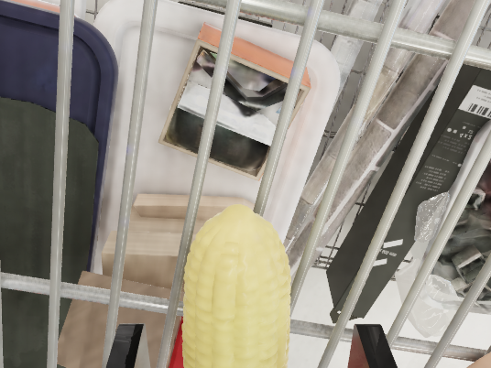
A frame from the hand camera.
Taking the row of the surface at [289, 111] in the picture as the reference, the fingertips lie below it.
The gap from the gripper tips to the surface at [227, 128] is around 378 millimetres.
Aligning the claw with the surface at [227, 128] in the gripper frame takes 10 millimetres left and 70 millimetres down.
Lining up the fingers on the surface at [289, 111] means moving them 11 millimetres right and 65 millimetres up.
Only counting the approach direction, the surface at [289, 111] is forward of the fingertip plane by 18 millimetres.
